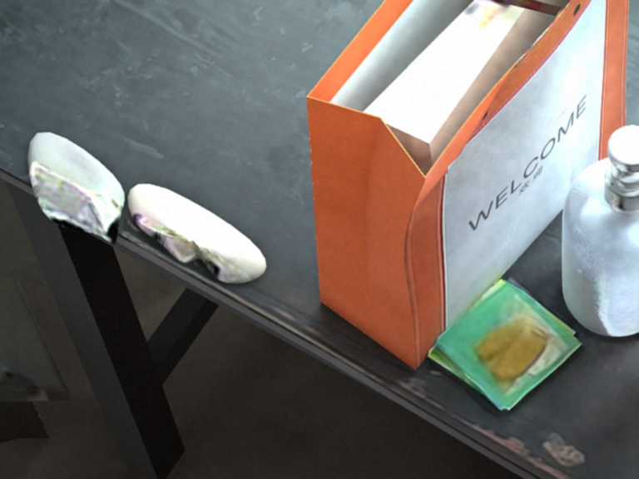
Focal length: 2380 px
Input: How far is the green sachet @ [504, 338] from me, looking through this camera? (in m)
Output: About 1.74 meters.
Input: Please estimate how far the spot at [91, 81] lies from the green sachet @ [504, 338]. (in m)
Output: About 0.40 meters.
Input: What's the camera's distance to the spot at [114, 212]? (in m)
Output: About 1.82 meters.
Input: Report the depth value at the spot at [91, 81]. (in m)
Output: About 1.88 meters.
Input: How far apart, point to point, are the spot at [319, 233] and the pale rounded wedge @ [99, 204]? (in m)
Output: About 0.23 meters.
